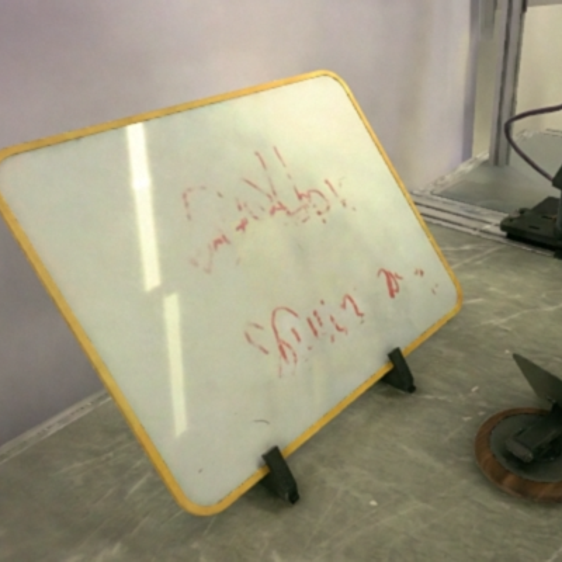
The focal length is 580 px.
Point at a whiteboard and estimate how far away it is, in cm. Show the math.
Position in the image: (226, 238)
Opposite edges: (150, 112), (335, 415)
Span in the image = √((335 − 150)² + (415 − 112)²) = 355 px
Actual span ≈ 28.1 cm
Distance = focal length × actual span ÷ span in the image = 580 × 28.1 ÷ 355 = 45.9 cm
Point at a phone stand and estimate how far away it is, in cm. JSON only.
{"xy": [531, 447], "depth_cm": 43.5}
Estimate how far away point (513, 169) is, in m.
1.04
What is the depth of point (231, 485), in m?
0.41
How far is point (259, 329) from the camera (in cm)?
45.7
